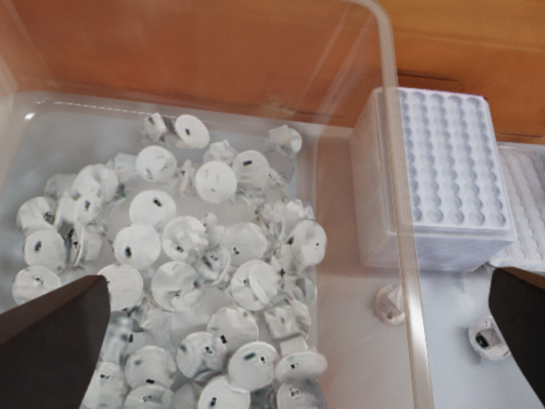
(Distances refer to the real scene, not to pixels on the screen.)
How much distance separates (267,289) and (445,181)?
154 mm

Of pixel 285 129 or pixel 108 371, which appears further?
pixel 285 129

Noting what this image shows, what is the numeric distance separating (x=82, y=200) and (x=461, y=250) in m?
0.289

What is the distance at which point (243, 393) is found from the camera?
0.292 metres

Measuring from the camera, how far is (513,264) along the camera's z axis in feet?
1.279

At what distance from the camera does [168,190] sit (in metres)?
0.379

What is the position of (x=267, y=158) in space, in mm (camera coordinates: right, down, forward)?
(-4, -38, 396)

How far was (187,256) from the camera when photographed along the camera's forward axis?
12.76 inches

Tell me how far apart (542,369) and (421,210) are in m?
0.255

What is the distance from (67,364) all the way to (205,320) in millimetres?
236

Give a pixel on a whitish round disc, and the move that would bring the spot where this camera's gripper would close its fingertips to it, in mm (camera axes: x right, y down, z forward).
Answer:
[177,276], offset (-70, 28, 208)

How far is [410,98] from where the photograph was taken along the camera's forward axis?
0.378 m

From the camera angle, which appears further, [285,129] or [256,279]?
[285,129]

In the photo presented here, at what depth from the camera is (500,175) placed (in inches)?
14.55

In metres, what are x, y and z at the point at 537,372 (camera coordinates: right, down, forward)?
(0.050, 0.032, 0.092)

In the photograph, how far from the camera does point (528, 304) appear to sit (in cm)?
9.4

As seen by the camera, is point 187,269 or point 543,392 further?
point 187,269

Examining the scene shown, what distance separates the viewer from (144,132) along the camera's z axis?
1.303 ft
